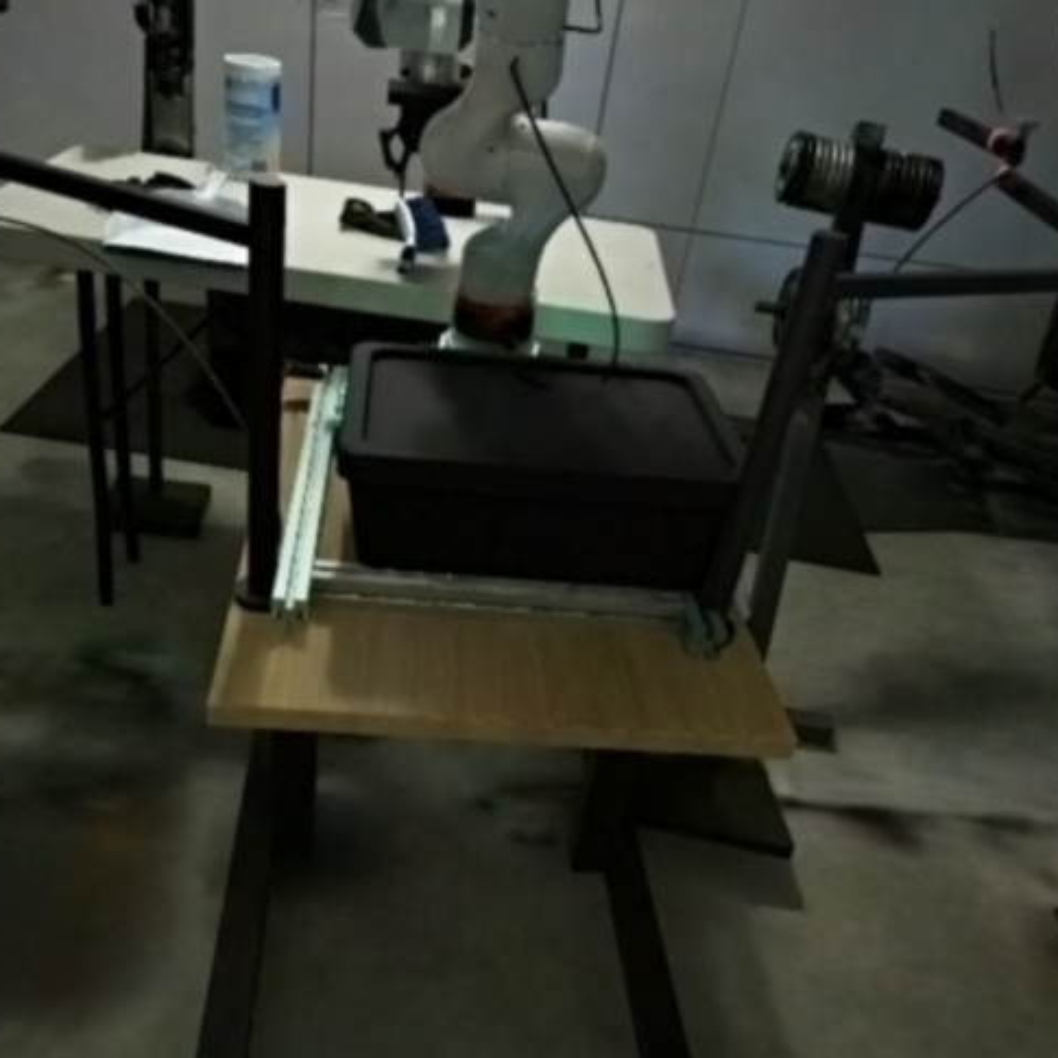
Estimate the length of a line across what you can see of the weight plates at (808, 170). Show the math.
Real size: about 13.8 cm
Opposite edges: (778, 163), (850, 182)
Apparent size = sqrt((850 - 778)^2 + (182 - 163)^2) = 74 px
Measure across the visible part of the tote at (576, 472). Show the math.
Real size: about 43.2 cm
Opposite edges: (336, 452), (737, 486)
Apparent size = sqrt((737 - 336)^2 + (486 - 452)^2) = 402 px
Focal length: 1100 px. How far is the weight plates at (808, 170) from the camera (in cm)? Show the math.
Distance from the camera = focal length * real size / apparent size = 1100 * 13.8 / 74 = 205.1 cm
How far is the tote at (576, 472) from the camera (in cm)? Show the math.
Distance from the camera = focal length * real size / apparent size = 1100 * 43.2 / 402 = 118.2 cm
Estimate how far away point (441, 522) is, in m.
1.217
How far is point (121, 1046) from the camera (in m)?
1.614
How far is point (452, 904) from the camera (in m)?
1.908
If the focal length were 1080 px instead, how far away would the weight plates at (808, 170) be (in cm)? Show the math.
Distance from the camera = focal length * real size / apparent size = 1080 * 13.8 / 74 = 201.4 cm
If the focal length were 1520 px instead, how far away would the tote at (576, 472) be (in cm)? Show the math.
Distance from the camera = focal length * real size / apparent size = 1520 * 43.2 / 402 = 163.3 cm
